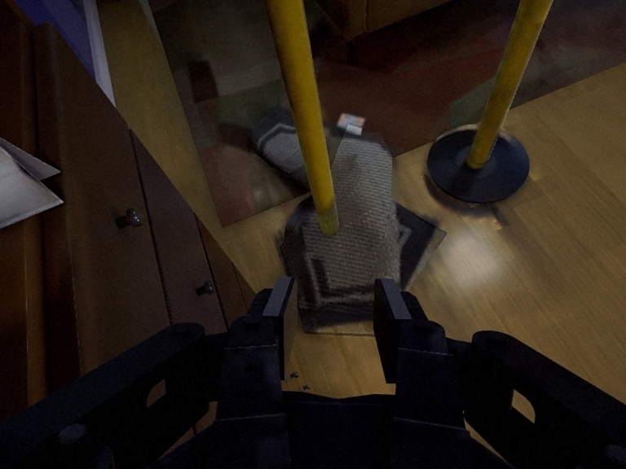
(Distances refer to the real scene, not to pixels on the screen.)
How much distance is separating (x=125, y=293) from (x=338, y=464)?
235mm

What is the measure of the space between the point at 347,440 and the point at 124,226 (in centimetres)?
27.3

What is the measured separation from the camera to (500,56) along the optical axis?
173.5 centimetres

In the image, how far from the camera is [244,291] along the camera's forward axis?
761mm

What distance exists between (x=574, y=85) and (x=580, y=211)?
590mm

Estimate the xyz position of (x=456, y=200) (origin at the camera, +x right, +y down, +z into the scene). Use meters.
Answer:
(0.505, -0.119, 1.446)

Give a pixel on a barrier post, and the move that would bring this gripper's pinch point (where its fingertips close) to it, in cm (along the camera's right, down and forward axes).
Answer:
(315,159), offset (-0.3, -21.5, 87.6)

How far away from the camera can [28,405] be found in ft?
0.574

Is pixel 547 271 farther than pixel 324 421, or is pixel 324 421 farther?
pixel 547 271

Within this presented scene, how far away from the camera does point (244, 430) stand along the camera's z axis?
0.214 feet

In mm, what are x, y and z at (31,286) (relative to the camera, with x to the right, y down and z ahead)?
(-143, 26, 207)

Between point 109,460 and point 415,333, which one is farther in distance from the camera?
point 415,333

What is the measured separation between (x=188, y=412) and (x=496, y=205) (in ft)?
4.836

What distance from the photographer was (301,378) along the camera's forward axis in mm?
1097

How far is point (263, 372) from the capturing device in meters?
0.085

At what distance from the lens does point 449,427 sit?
0.066 meters

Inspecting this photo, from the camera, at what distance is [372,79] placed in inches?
69.94
